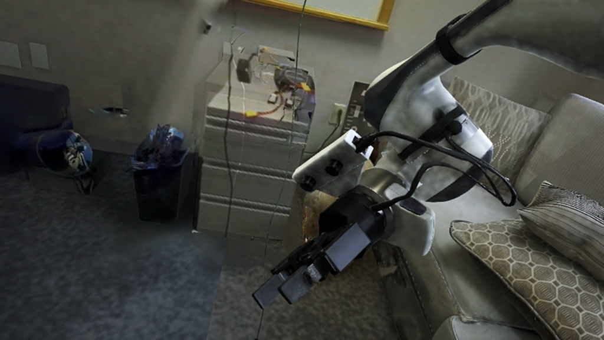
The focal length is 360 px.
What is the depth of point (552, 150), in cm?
151.2
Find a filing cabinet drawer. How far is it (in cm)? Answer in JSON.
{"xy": [226, 119], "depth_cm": 131.7}
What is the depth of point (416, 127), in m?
0.43
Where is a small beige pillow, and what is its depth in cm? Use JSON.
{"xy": [570, 209], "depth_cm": 86.6}
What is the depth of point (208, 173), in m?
1.44
